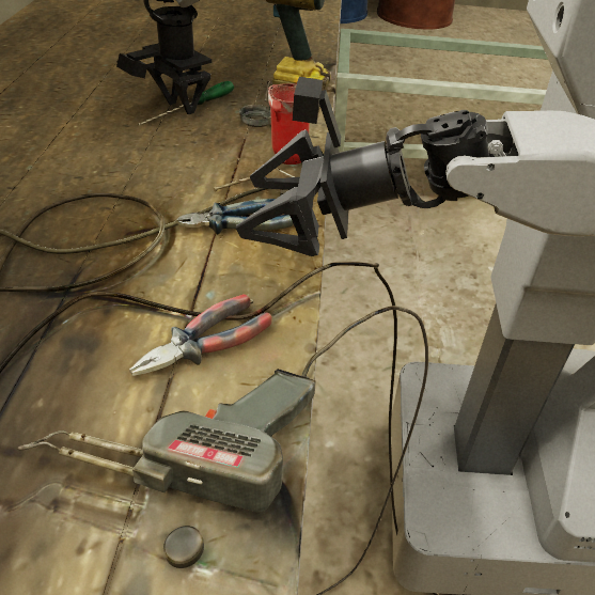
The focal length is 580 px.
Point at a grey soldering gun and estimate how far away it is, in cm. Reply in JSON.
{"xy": [229, 454], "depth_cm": 49.9}
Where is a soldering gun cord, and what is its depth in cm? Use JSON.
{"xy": [420, 400], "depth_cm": 91.6}
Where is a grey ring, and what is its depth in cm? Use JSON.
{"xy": [244, 110], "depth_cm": 106.3}
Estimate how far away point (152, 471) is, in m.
0.49
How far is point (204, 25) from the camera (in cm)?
140.7
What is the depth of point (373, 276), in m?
2.11
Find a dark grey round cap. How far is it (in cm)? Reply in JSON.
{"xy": [177, 551], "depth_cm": 47.3}
